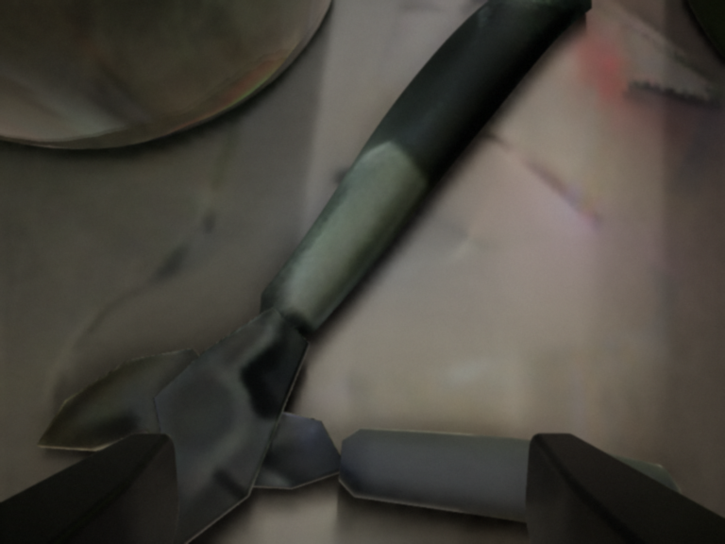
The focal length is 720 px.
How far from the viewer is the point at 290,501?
0.122m

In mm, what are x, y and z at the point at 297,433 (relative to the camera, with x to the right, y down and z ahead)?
(-11, 27, 122)

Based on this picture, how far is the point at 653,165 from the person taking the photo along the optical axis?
14.8 cm

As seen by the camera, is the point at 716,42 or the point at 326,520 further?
the point at 716,42

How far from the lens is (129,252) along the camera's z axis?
0.447 ft

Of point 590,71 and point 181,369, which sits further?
point 590,71

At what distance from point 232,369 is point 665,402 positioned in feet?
0.257

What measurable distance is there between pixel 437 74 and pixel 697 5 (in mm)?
61

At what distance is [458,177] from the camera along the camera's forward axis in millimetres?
145

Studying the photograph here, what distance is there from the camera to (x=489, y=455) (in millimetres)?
115

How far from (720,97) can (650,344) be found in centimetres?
5.9

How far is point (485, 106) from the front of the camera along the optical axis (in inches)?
5.67

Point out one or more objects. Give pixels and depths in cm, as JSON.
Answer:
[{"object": "cutting pliers", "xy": [200, 406], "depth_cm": 12.0}]

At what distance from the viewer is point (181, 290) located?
134mm

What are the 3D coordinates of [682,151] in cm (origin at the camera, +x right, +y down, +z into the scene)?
(6.7, -2.5, 15.0)

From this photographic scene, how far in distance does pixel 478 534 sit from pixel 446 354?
3.1cm

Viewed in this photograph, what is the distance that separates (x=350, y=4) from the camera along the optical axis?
0.159 m
